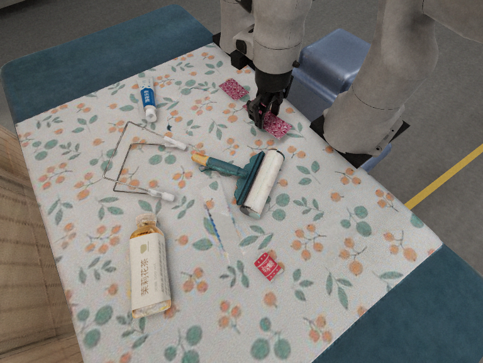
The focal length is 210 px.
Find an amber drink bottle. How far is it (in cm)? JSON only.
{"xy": [149, 279], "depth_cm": 37.8}
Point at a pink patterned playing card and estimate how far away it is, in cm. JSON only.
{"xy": [239, 91], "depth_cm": 64.9}
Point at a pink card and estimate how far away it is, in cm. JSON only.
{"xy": [269, 123], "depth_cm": 55.1}
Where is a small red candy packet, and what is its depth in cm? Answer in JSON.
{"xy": [275, 270], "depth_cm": 42.4}
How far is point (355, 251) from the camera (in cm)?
44.4
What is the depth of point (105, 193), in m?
0.508
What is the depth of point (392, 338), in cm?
37.9
